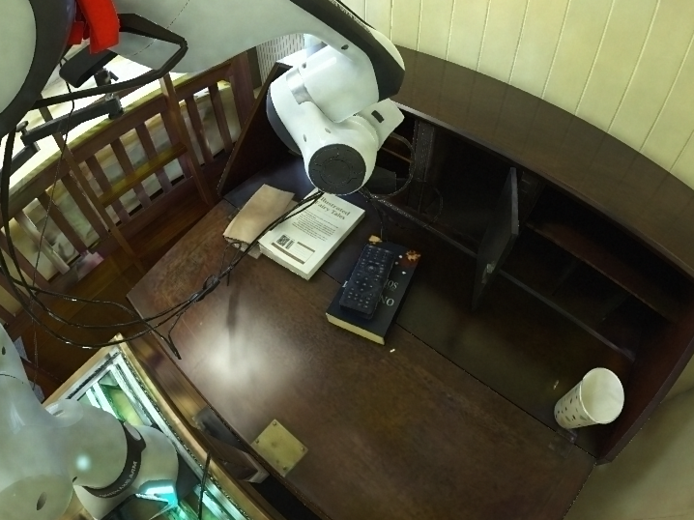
shallower of the compartment door @ [506, 211] and the remote control @ [362, 279] - the compartment door
range the compartment door @ [506, 211] to the white patterned paper cup @ [589, 409] - 14.8 inches
estimated 3D distance, pixel [614, 187] to the remote control @ [362, 279] - 18.4 inches
